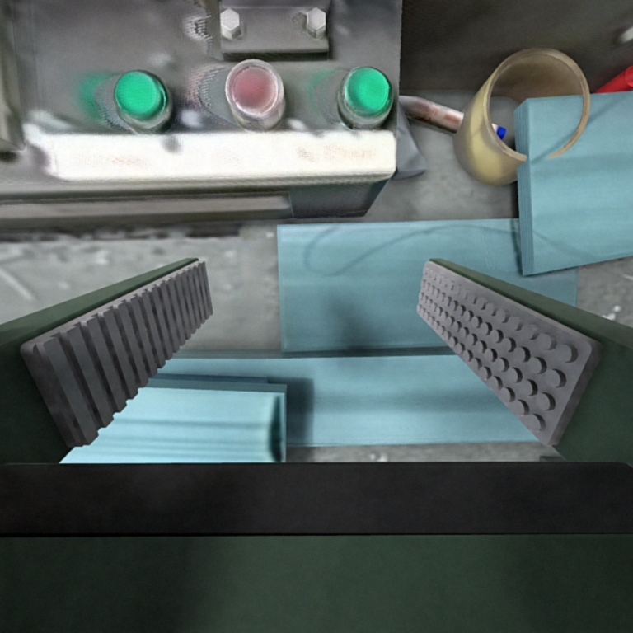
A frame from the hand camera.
Input: Judging from the image, how far is the green-topped cylinder near 142,89 from the pink-topped cylinder near 250,97 (millimetres)?
Output: 56
Input: camera distance: the beige tape roll near 471,140 less than the spot at 443,266?
Output: nope
Input: What is the Euclidean distance between the spot at 261,121 and the beige tape roll near 471,140 (millimetres)?
Output: 178
Input: How far does the camera sit from the green-topped cylinder near 142,89 (millimetres)?
Output: 138
